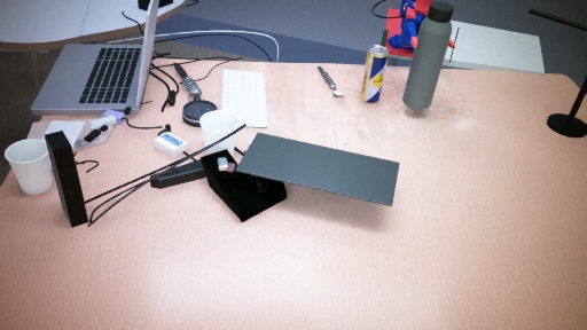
Quick one: depth of the dark grey bottle at x=432, y=63 in inches? Tell me briefly.
The dark grey bottle at x=432, y=63 sits about 49.2 in away.

distance from camera to the white cup at x=23, y=164 in inches? Tell me briefly.
Around 38.0 in.

Say the depth of the small white box at x=169, y=141. Answer in inches. Tell me briefly.
Approximately 45.5 in.

How distant is the white cup at x=23, y=164 from the small white box at x=169, y=141 in inches? Tell me briefly.
Around 11.6 in.

How far off is the point at x=249, y=111 from whoever took this picture in inches? Tell me briefly.
It's roughly 51.3 in from the lens.

What's the depth of the silver laptop at x=88, y=83 in this frame in inches? Tell me briefly.
Its depth is about 52.4 in.

How far would I have to move to get from the point at x=274, y=172 to the yellow can at x=375, y=86 in a straight line in inches? Tell me briefly.
approx 18.4 in

